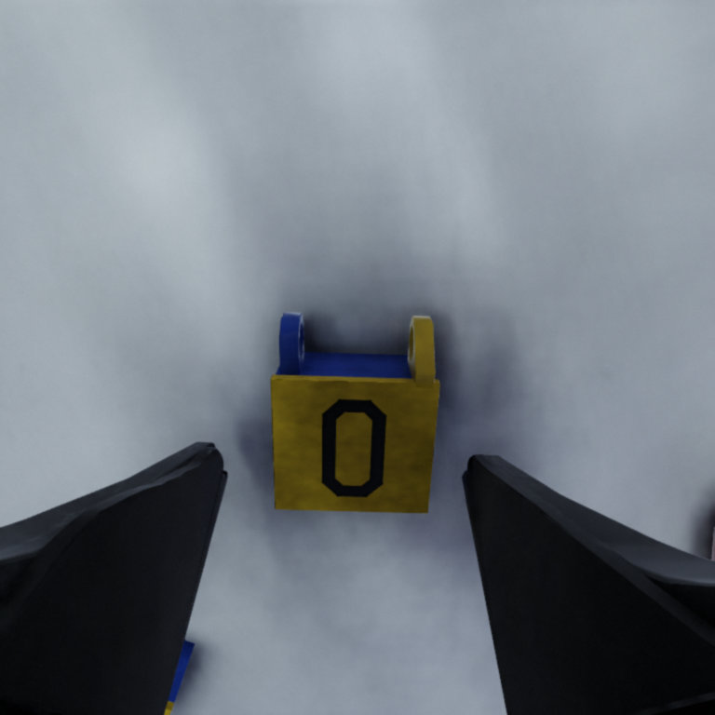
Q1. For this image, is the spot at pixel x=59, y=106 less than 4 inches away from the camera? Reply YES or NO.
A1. NO

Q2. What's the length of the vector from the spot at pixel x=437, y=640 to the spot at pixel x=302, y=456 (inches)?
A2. about 4.4 inches

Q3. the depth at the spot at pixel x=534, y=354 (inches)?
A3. about 6.0 inches

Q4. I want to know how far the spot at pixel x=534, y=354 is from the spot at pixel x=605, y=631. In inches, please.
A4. about 3.7 inches

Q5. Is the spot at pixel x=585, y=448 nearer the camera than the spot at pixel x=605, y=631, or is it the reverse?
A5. the spot at pixel x=605, y=631

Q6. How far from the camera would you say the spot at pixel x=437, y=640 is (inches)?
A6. about 7.7 inches

